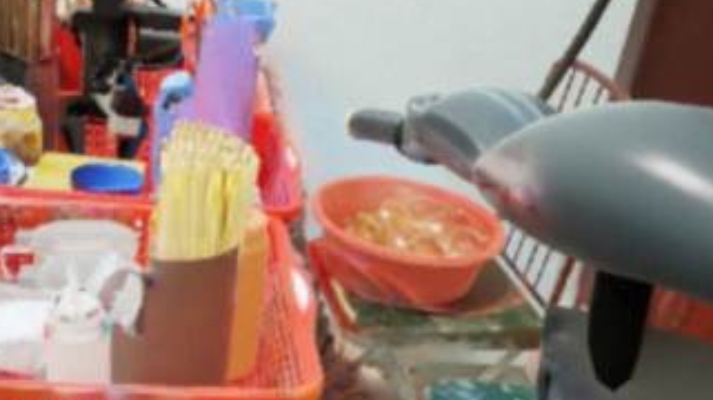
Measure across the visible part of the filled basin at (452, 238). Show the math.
Actual size ~ 31.9 cm
Edges: (322, 240), (506, 240)
Apparent size = 506 - 322 = 184 px
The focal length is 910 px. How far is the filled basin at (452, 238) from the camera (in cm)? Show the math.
Distance = focal length * actual size / apparent size = 910 * 31.9 / 184 = 157.8 cm
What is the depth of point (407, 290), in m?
1.517
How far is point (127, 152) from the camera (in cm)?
115.9
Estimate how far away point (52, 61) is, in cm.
108.1
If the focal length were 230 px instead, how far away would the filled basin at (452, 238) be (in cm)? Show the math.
Distance = focal length * actual size / apparent size = 230 * 31.9 / 184 = 39.9 cm
